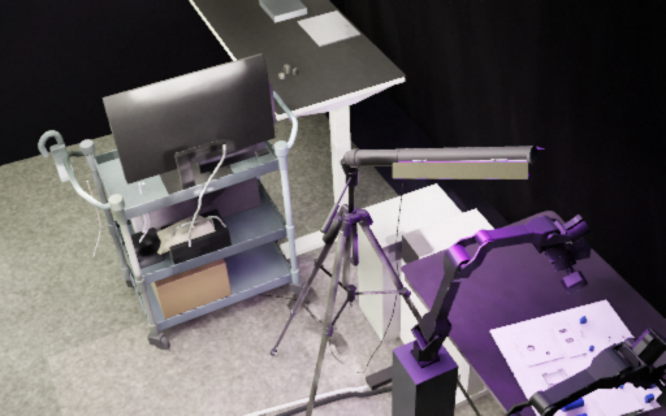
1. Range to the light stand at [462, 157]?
Approximately 1.96 m.
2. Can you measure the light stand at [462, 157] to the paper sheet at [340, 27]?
Approximately 1.93 m.
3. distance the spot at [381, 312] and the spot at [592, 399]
Looks like 1.19 m.
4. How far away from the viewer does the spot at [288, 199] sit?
The camera is 3.23 m from the spot at [288, 199].
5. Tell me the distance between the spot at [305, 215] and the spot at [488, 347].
I'd say 1.80 m.
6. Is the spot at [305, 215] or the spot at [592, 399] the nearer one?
The spot at [592, 399].
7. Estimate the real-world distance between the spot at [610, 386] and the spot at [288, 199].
It's about 1.74 m.
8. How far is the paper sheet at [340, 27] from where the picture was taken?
Around 3.73 m.
